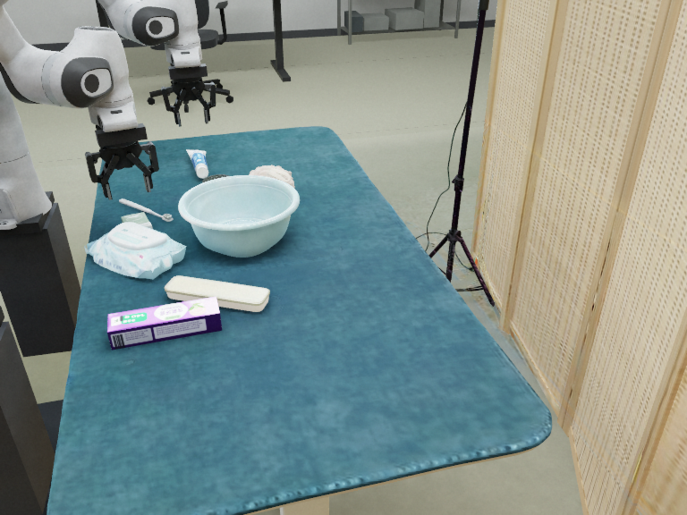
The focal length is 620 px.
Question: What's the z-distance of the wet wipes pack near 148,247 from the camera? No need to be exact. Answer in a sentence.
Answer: In this image, the depth of the wet wipes pack near 148,247 is roughly 1.2 m.

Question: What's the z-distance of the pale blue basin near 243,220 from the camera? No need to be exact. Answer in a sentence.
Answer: In this image, the depth of the pale blue basin near 243,220 is roughly 1.4 m.

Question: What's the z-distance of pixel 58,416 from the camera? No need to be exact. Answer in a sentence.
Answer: In this image, the depth of pixel 58,416 is roughly 1.7 m.

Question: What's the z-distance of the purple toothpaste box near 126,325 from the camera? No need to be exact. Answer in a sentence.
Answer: In this image, the depth of the purple toothpaste box near 126,325 is roughly 1.0 m.

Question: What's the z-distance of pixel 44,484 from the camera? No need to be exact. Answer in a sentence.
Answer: In this image, the depth of pixel 44,484 is roughly 1.2 m.

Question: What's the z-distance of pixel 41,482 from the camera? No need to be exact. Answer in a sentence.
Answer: In this image, the depth of pixel 41,482 is roughly 1.2 m.

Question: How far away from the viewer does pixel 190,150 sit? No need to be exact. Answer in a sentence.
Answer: The range from the camera to pixel 190,150 is 1.8 m.

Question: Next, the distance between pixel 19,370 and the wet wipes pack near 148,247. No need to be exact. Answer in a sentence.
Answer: Between pixel 19,370 and the wet wipes pack near 148,247, the distance is 0.3 m.

